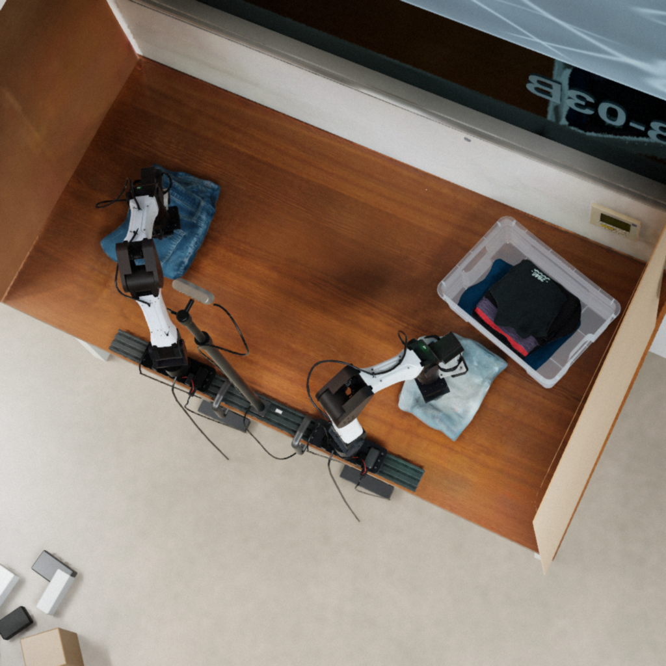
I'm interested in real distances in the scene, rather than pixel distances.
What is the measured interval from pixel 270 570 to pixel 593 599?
96.5 centimetres

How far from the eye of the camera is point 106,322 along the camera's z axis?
12.581 feet

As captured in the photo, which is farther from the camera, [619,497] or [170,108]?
[619,497]

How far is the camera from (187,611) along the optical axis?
4.327 meters

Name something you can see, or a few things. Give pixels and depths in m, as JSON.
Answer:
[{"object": "small black folded cloth", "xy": [521, 311], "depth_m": 3.592}]

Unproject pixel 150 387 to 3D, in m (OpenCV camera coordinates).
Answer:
(-0.580, 0.173, 4.550)

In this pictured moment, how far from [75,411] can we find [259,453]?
2.023 feet

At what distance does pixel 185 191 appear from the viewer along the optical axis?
152.16 inches

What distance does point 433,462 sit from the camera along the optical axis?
3.612 meters

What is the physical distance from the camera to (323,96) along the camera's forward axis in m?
3.691

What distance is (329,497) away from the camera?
437.3cm

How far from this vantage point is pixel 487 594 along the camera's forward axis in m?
4.229

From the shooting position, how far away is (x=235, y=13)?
11.811ft

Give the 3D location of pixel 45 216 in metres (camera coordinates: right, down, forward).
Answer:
(-0.789, -0.319, 3.932)

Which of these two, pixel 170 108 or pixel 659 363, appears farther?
pixel 659 363

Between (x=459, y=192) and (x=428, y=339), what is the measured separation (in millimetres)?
432

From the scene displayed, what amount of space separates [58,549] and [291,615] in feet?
2.498

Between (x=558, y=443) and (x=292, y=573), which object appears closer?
(x=558, y=443)
